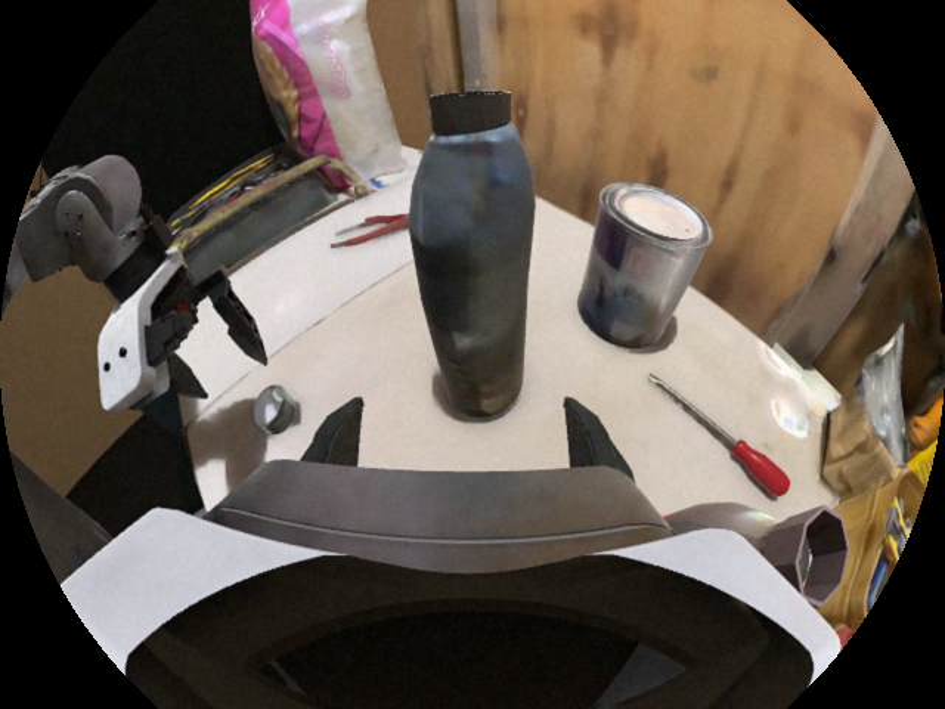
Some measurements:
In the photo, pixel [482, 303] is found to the right of the gripper.
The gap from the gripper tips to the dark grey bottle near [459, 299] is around 7 centimetres.
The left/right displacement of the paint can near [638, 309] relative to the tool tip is 16 centimetres to the right.
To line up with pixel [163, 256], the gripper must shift left.
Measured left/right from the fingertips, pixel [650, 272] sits 15 centimetres to the right.
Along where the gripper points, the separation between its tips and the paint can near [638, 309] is 14 centimetres.
